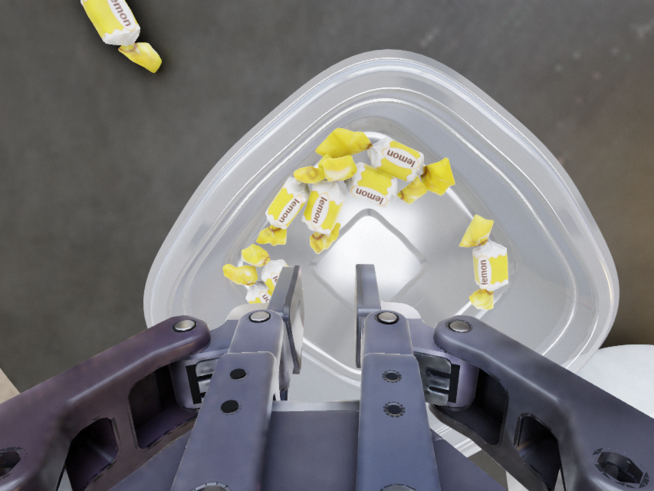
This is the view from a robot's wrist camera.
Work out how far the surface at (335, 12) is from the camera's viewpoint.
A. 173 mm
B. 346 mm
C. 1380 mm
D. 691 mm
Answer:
A
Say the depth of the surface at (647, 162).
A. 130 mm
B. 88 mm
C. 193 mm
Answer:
C
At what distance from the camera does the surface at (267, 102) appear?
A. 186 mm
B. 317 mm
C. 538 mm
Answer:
A
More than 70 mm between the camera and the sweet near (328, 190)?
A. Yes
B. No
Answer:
A
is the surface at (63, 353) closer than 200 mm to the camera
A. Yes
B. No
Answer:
B
